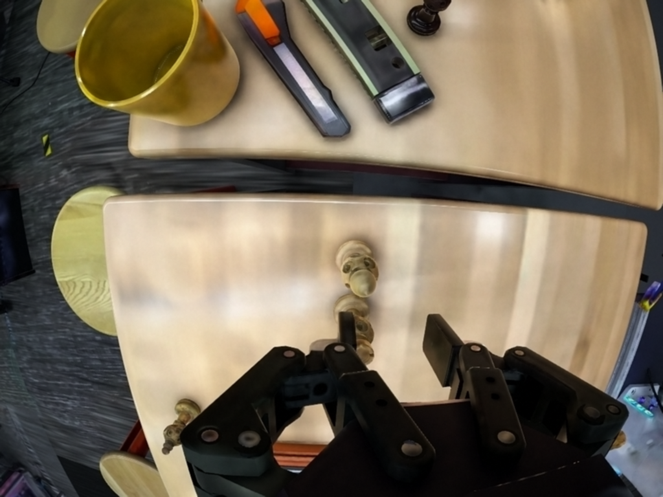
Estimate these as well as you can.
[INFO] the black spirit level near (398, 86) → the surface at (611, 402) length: 0.232 meters
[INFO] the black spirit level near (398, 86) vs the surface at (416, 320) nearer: The black spirit level near (398, 86)
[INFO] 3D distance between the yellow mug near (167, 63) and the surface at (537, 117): 0.327 meters
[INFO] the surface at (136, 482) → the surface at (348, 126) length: 1.140 meters
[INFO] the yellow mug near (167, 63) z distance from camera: 0.222 meters
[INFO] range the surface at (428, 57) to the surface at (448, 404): 0.252 meters
